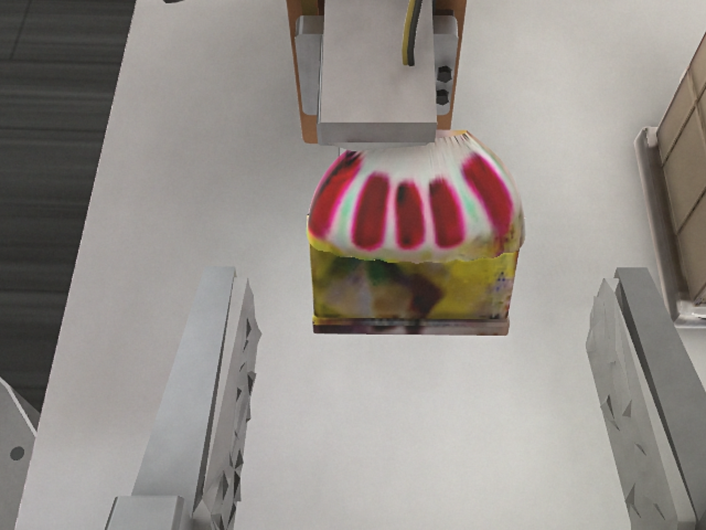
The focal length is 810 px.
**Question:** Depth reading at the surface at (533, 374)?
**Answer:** Close to 33.5 centimeters.

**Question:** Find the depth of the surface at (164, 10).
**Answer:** The camera is 44.1 centimeters from the surface at (164, 10).

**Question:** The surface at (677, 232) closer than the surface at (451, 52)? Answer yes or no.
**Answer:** No

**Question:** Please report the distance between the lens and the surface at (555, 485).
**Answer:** Looks like 31.3 centimeters.

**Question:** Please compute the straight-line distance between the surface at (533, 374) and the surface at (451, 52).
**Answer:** roughly 18.3 centimeters

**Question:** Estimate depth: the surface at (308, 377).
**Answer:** It's roughly 33.6 centimeters from the lens.

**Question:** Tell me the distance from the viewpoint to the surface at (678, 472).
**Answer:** 9.1 centimeters, roughly.

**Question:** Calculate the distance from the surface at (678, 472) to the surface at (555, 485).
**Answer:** Estimated: 23.4 centimeters.

